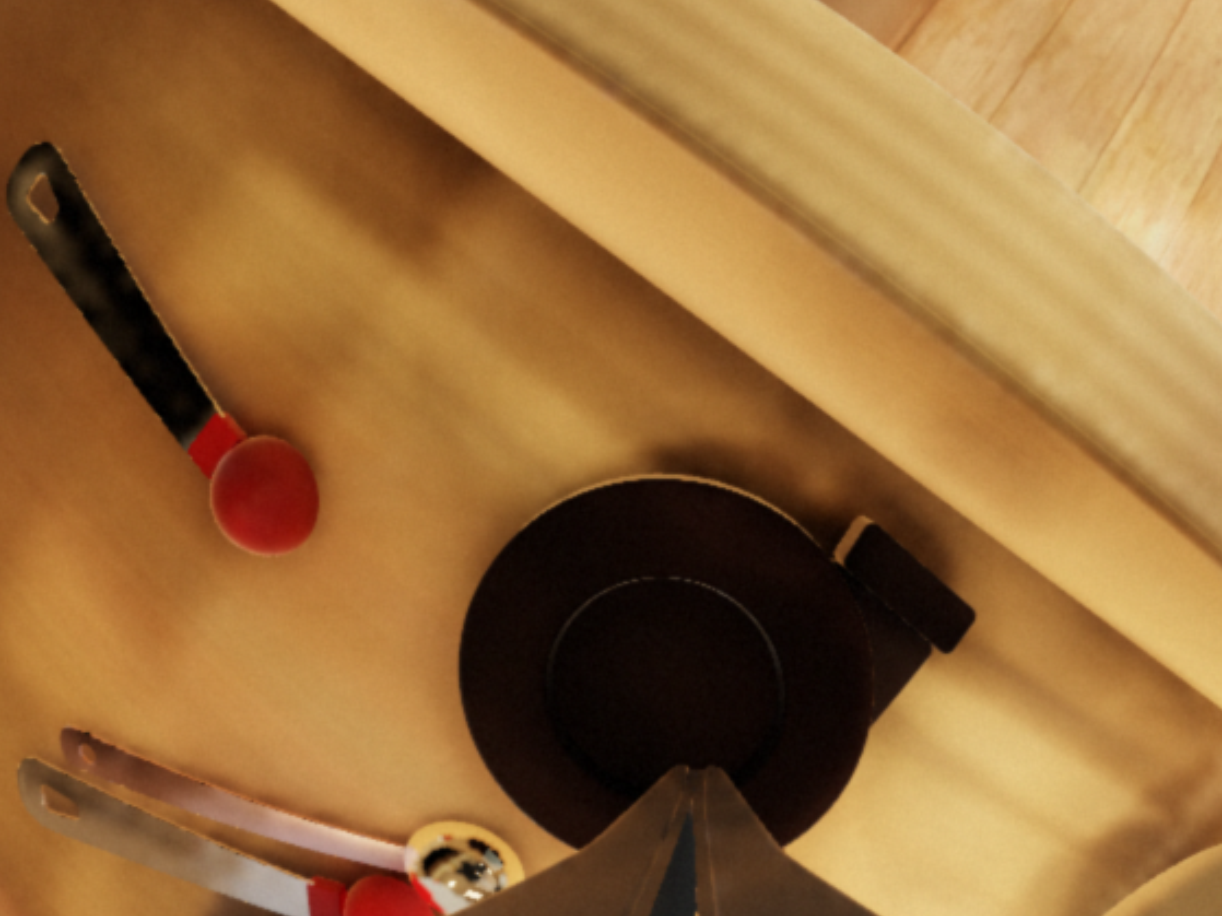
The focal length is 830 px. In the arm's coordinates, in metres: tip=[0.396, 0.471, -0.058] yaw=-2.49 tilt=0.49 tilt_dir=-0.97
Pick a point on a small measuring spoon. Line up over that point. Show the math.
Small measuring spoon: at (460, 855)
Spot straight below the gripper: (696, 720)
Gap right in the image ≈ -0.040 m
Gap up in the image ≈ -0.029 m
Image right, in the arm's axes = (cos(yaw), sin(yaw)) = (cos(-2.49), sin(-2.49)) = (-0.795, -0.606)
Image up, in the arm's axes = (-sin(yaw), cos(yaw)) = (0.606, -0.795)
Move = gap right · image right + gap up · image up = -0.040 · (-0.795, -0.606) + (-0.029) · (0.606, -0.795) = (0.014, 0.047) m
Goal = tip + move = (0.396, 0.471) + (0.014, 0.047) = (0.410, 0.518) m
Length of the move = √(0.014² + 0.047²) = 0.049 m
Lined up already (within 0.02 m)? 0.049 ≥ 0.02, so no
